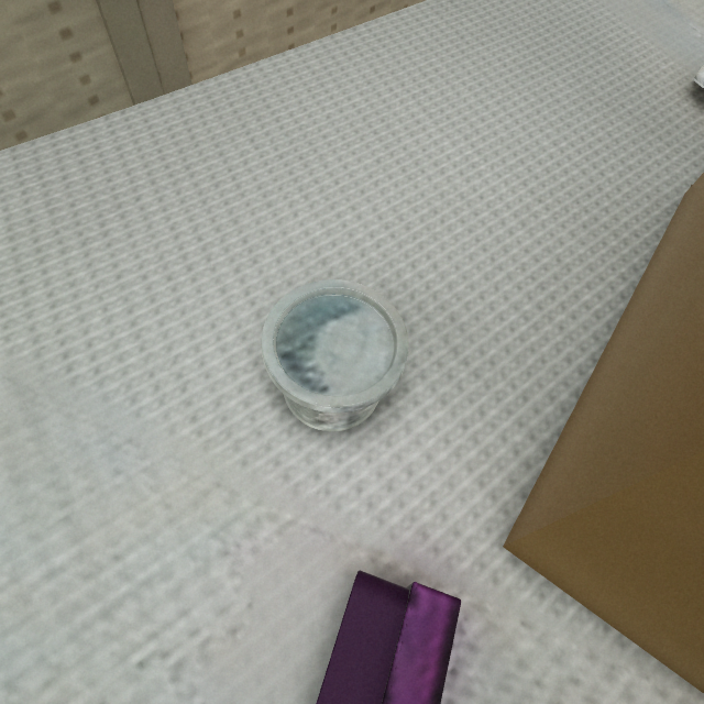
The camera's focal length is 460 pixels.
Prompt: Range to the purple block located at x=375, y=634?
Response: Close to 14.8 centimetres.

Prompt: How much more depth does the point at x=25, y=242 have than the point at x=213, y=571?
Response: That's about 6.8 centimetres.

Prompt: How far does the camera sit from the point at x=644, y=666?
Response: The depth is 17.4 centimetres.

